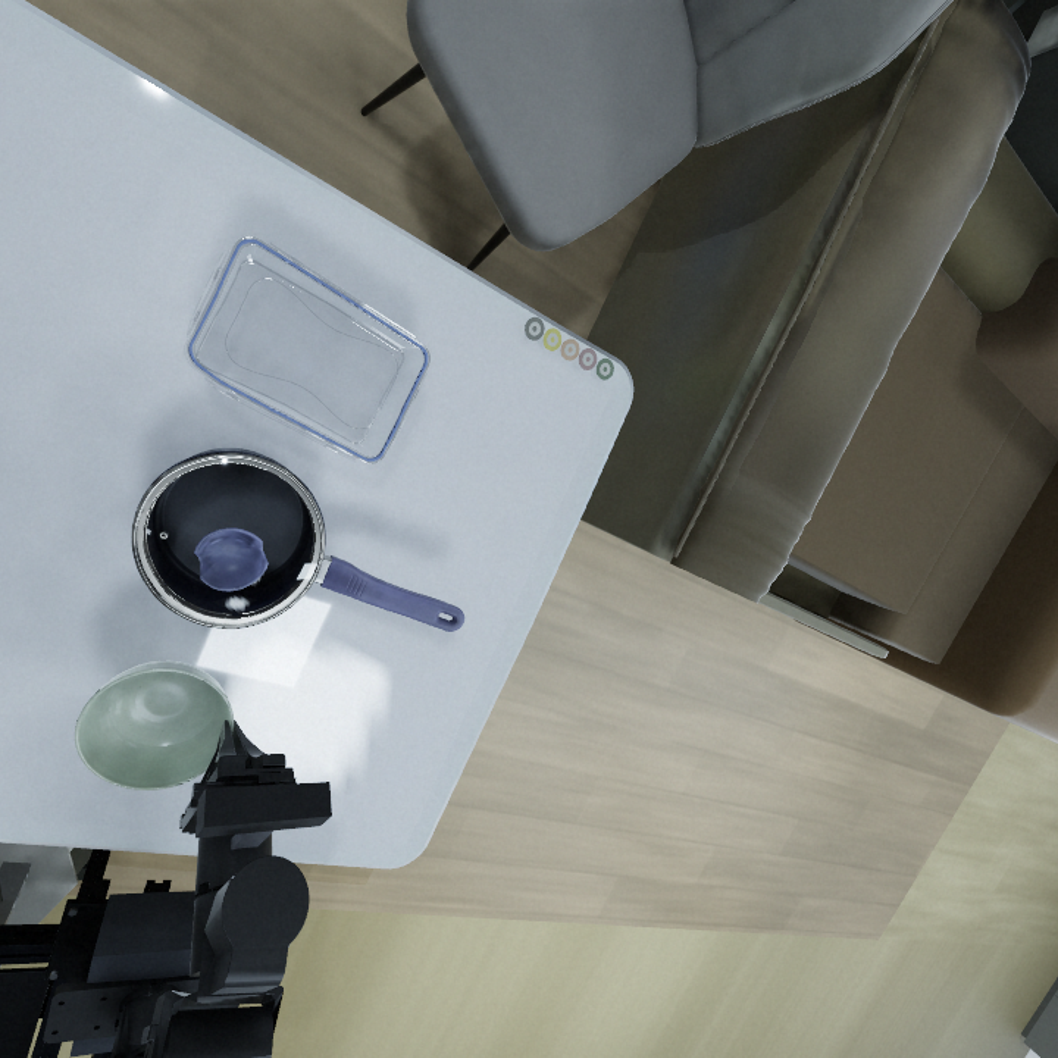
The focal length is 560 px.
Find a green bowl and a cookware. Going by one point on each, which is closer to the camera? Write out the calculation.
Green bowl: pixel (146, 739), depth: about 57.2 cm
Cookware: pixel (256, 563), depth: about 49.5 cm
Comparison: 49.5 < 57.2
Answer: cookware
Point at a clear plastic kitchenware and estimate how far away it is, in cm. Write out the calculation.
Pixel: (353, 353)
Edge pixels: (271, 418), (339, 286)
Size in pixels = sqrt((339 - 271)^2 + (418 - 286)^2) = 148 px
True size: about 13.4 cm
Distance from the camera = focal length * true size / size in pixels = 560 * 13.4 / 148 = 50.7 cm
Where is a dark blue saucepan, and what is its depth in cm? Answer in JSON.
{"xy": [344, 579], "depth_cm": 57.1}
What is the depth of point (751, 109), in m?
0.850
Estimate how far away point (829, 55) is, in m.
0.752
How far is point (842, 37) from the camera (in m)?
0.738
